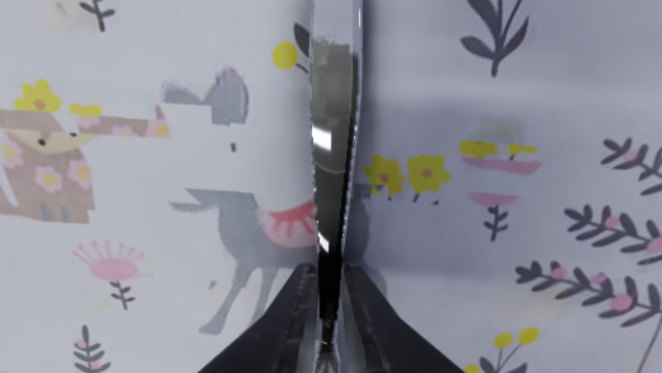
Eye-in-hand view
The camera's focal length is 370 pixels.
the point at (x=363, y=276) camera depth (millimetres): 102
distance camera to the point at (x=325, y=47) (millimetres): 92
depth to the point at (x=383, y=0) (millimetres): 97
